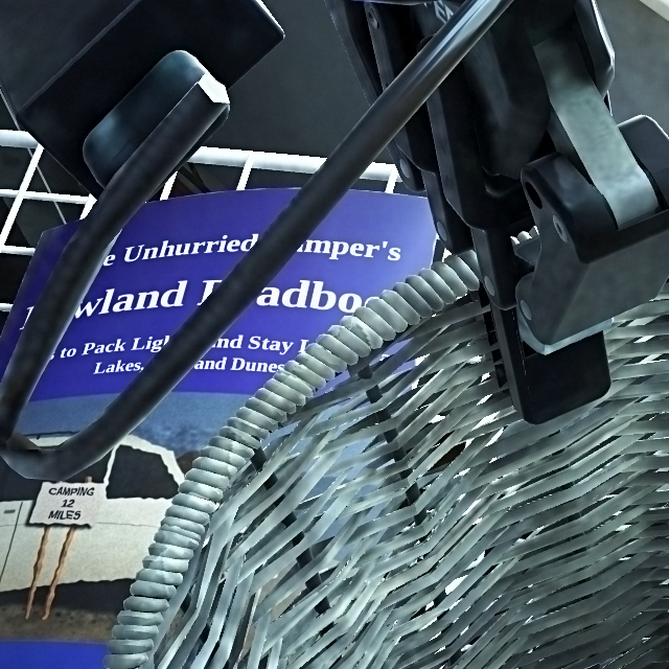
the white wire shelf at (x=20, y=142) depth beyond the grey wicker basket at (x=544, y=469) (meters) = 0.351
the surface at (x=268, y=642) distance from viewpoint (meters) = 0.522
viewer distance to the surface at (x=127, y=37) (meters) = 0.351
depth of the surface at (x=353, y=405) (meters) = 0.524
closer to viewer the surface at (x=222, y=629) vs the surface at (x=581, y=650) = surface at (x=222, y=629)
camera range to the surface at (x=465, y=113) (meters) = 0.466
